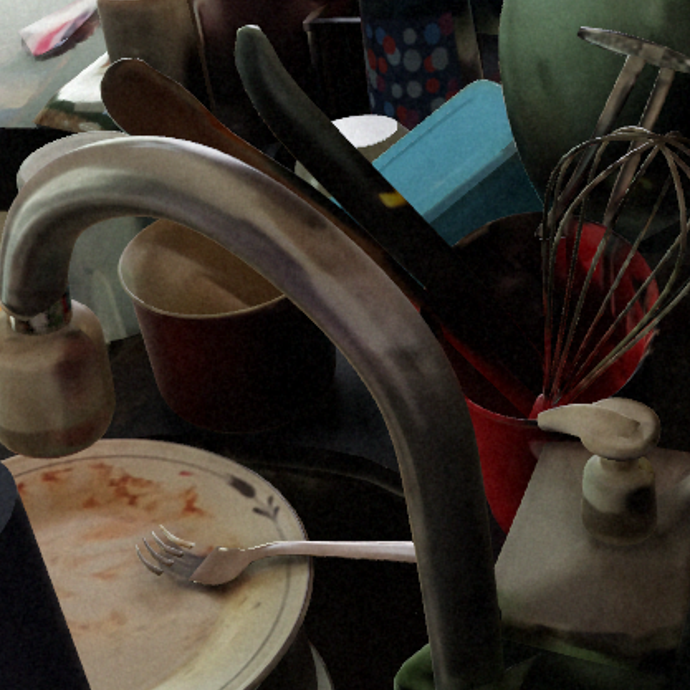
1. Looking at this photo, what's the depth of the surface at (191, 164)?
34.1 centimeters
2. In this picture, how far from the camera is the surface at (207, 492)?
66.0 centimeters
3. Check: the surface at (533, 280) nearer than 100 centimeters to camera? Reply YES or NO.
YES
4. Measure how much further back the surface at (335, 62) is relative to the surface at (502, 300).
40.9 centimeters
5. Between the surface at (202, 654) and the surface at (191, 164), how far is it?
30.6 centimeters
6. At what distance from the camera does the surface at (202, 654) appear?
56.8 centimeters
